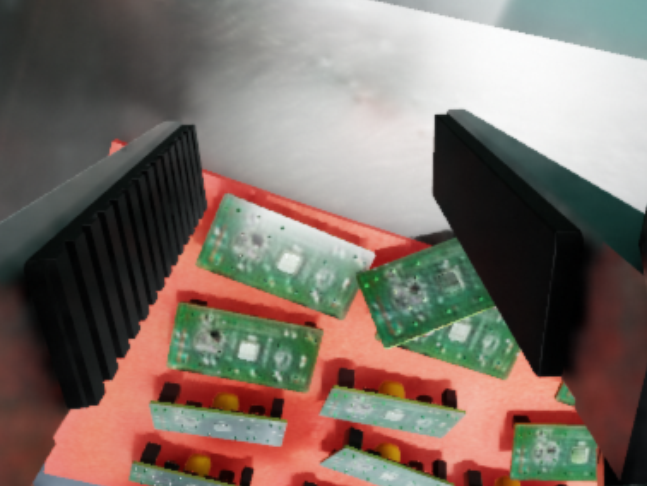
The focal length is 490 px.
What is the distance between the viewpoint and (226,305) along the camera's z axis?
0.20 metres

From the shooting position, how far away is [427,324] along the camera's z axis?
163 millimetres

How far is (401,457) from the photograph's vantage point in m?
0.25

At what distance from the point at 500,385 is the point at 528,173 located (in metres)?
0.18

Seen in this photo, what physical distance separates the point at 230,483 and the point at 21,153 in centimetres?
17.0

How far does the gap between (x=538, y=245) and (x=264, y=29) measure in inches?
4.78

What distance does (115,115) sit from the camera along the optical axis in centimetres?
16.7

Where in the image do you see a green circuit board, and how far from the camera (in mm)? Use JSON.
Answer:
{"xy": [271, 355], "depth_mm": 199}

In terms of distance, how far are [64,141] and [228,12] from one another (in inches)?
2.97

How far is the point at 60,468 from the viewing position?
10.58 inches

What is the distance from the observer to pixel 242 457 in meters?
0.26

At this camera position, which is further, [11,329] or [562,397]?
[562,397]

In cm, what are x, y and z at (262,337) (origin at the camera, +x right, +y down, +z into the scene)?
(-2.3, 3.6, 19.7)

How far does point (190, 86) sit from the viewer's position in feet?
0.52

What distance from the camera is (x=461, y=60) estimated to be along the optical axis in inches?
5.86

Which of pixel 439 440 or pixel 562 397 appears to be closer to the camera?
pixel 562 397

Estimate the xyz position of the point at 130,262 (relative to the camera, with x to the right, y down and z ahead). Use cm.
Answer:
(-2.8, 0.2, 7.3)

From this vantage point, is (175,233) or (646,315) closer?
(646,315)
